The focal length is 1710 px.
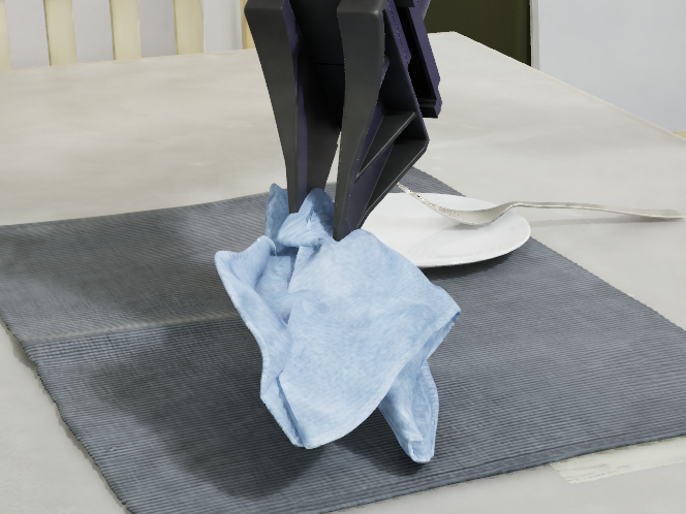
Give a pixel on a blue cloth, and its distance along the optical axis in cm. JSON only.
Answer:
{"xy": [330, 334], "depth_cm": 76.5}

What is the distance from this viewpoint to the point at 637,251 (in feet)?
3.383

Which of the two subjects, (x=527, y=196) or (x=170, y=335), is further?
(x=527, y=196)

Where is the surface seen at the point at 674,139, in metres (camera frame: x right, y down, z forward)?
(0.246, -0.087, 1.267)

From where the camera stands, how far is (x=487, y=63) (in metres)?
1.504

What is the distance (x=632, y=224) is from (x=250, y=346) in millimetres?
309

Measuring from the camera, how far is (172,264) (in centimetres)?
100.2

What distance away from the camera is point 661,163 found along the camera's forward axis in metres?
1.208

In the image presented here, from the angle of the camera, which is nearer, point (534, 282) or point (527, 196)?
point (534, 282)

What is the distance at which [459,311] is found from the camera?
81.4 centimetres

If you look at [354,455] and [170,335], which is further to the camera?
[170,335]

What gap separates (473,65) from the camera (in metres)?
1.497

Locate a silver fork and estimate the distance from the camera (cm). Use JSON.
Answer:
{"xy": [500, 210], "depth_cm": 105.1}

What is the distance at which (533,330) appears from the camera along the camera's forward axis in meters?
0.904

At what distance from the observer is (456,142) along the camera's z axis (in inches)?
49.62

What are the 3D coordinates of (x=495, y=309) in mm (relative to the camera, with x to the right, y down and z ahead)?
(83, 28, 934)

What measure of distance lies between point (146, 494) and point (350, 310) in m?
0.132

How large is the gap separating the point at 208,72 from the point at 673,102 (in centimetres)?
132.9

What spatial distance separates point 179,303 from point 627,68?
1768mm
